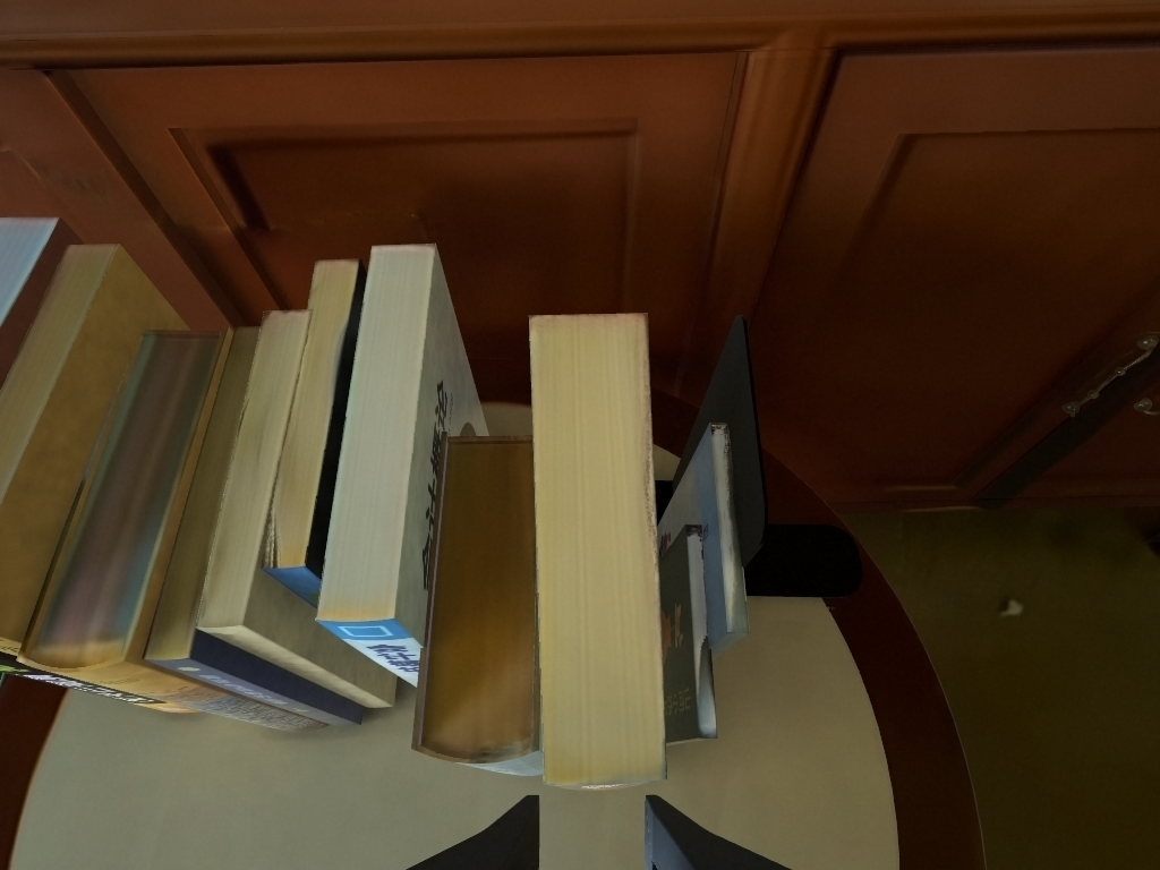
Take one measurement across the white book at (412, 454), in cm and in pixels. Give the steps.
Physical span ≈ 17.6 cm
Edges: (381, 664), (441, 263)
Span in pixels = √((441 − 381)² + (664 − 263)²) = 405 px
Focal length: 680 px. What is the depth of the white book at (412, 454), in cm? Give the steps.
Distance from the camera = focal length × physical span / span in pixels = 680 × 17.6 / 405 = 29.6 cm
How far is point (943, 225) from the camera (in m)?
0.444
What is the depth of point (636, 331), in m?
0.273
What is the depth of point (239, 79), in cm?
36.1
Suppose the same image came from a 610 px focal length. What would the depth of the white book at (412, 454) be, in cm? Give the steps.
Distance from the camera = focal length × physical span / span in pixels = 610 × 17.6 / 405 = 26.5 cm
